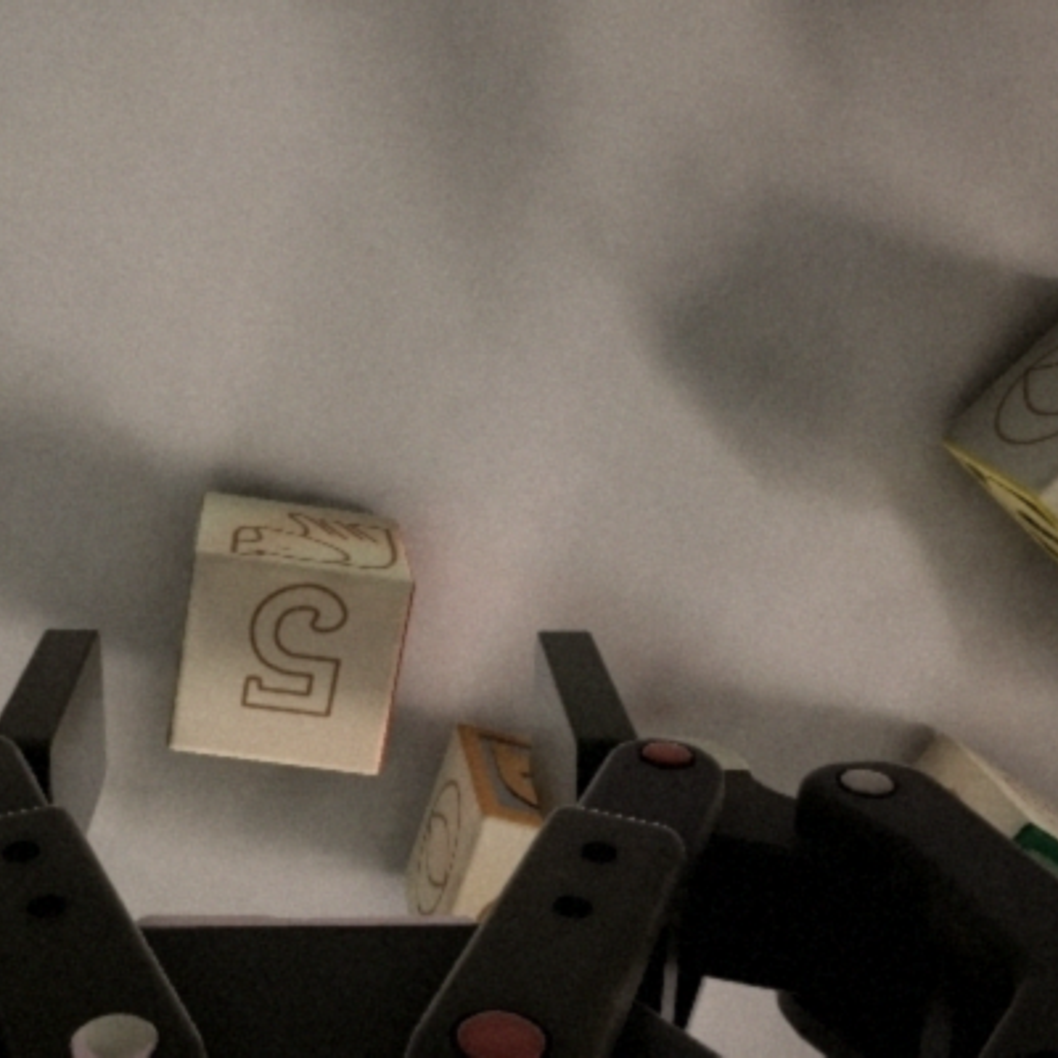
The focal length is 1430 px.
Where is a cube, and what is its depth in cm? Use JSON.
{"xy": [265, 675], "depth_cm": 19.7}
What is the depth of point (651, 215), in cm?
21.1
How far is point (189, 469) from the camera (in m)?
0.220
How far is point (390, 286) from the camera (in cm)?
21.2
